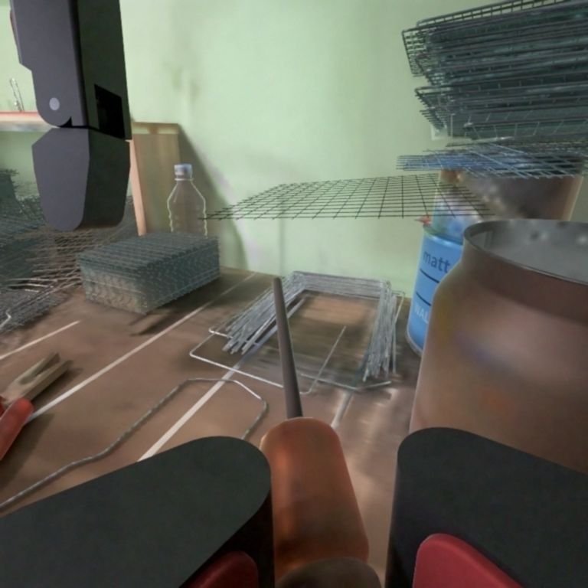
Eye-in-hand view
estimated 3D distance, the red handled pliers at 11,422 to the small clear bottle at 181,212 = 0.31 metres
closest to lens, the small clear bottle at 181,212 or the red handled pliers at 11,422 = The red handled pliers
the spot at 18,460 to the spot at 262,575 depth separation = 0.14 metres
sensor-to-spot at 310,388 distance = 0.28 metres
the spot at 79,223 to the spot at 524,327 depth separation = 0.06 metres
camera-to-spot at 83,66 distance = 0.18 metres
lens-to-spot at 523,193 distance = 0.25 metres
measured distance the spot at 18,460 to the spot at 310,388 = 0.19 metres
